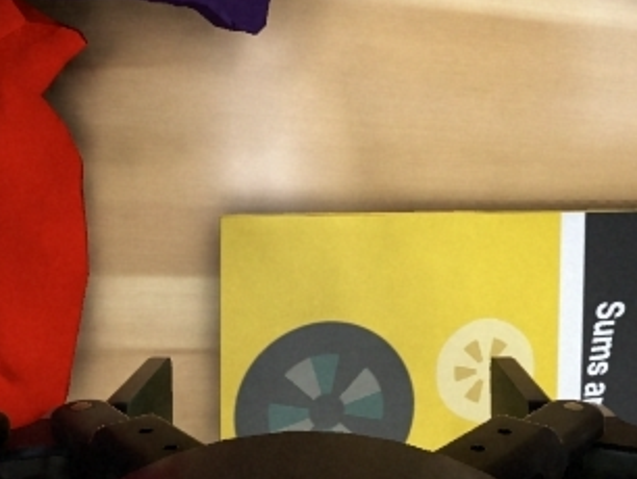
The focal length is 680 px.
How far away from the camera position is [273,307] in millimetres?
245

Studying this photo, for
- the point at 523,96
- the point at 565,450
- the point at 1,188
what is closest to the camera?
the point at 565,450

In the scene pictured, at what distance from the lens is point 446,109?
0.852ft

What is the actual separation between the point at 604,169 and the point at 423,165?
0.08 metres

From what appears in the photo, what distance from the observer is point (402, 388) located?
10.14 inches

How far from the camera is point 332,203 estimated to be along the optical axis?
256 millimetres

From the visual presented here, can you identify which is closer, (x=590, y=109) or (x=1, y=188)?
(x=1, y=188)

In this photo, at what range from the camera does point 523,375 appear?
0.541 ft

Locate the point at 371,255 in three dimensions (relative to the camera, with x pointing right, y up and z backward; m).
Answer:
(0.020, -0.005, -0.250)

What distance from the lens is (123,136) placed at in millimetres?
240

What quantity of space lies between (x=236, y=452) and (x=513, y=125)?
22.8 cm

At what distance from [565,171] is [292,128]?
112mm

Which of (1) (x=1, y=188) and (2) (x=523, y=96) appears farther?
(2) (x=523, y=96)

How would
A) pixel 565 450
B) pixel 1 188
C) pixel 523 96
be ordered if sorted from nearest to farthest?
1. pixel 565 450
2. pixel 1 188
3. pixel 523 96

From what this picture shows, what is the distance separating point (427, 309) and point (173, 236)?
3.81 inches

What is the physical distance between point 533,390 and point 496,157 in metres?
0.13

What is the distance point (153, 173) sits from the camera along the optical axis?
24.3cm

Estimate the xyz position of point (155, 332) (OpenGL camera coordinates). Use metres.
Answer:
(-0.058, -0.033, -0.249)

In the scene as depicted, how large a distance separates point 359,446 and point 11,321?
193 millimetres

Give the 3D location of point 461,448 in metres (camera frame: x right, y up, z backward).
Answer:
(0.023, -0.033, -0.111)

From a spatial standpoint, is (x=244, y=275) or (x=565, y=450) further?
(x=244, y=275)

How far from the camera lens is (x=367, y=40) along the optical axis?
251mm

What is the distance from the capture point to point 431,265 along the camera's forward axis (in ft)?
0.83
